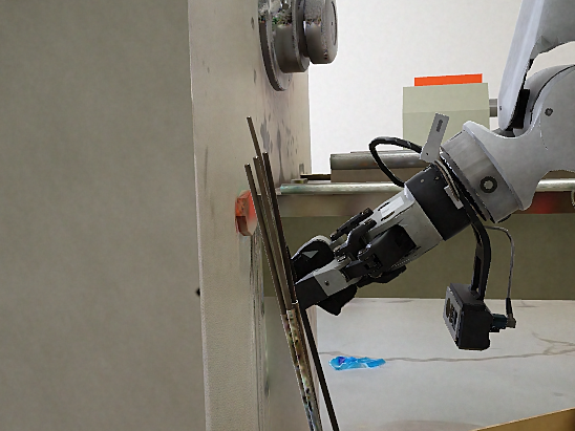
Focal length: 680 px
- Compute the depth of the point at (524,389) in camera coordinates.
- 1986 millimeters
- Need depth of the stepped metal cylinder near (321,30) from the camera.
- 1007 millimeters
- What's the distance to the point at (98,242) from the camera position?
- 751 millimeters
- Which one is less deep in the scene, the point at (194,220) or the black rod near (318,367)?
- the black rod near (318,367)
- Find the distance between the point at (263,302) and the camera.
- 993 millimeters
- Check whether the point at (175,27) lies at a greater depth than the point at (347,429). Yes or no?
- no
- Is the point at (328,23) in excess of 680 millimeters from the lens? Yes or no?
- yes
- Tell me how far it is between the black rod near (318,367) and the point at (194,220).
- 231 millimeters
